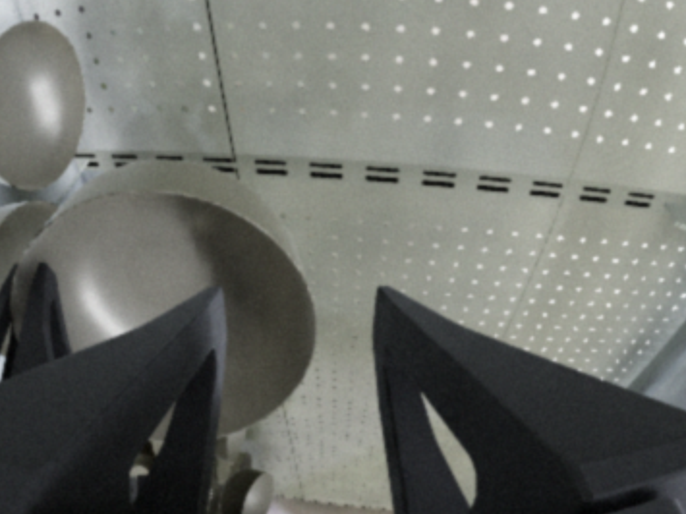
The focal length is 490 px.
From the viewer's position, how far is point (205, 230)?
0.226m

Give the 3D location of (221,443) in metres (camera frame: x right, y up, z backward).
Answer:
(-0.173, -0.276, -0.664)

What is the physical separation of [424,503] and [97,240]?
194 mm

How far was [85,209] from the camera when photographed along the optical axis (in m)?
0.191

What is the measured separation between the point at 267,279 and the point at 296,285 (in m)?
0.024

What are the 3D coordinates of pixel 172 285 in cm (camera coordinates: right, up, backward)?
(-8.6, -1.5, -23.6)

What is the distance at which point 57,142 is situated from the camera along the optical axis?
13.46 inches

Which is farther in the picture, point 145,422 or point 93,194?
point 93,194

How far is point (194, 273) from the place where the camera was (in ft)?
0.773

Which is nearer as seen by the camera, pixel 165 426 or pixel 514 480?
pixel 514 480

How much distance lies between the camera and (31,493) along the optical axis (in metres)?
0.027

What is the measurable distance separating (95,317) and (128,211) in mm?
62

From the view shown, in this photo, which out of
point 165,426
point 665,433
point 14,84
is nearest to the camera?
point 665,433

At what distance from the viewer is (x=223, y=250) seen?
0.232 metres

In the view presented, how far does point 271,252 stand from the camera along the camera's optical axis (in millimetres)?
223

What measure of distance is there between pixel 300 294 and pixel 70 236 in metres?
0.109

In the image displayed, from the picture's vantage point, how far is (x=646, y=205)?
0.403 meters

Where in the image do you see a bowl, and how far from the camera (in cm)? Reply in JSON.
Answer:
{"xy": [4, 89], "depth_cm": 29.5}
